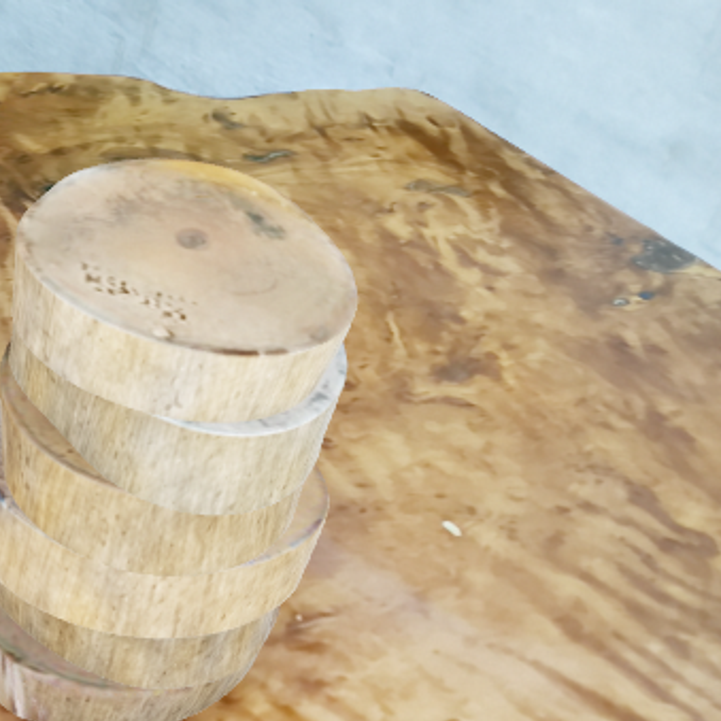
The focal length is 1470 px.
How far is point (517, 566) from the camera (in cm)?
42.4
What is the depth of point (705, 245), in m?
1.266
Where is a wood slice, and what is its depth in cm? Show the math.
Position in the image: (173, 277)
Edge pixels: (14, 261), (352, 317)
Apparent size = sqrt((352 - 14)**2 + (317 - 261)**2) = 343 px
Real size ~ 6.8 cm
Distance from the camera = focal length * real size / apparent size = 1470 * 6.8 / 343 = 29.1 cm
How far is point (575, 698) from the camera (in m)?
0.388
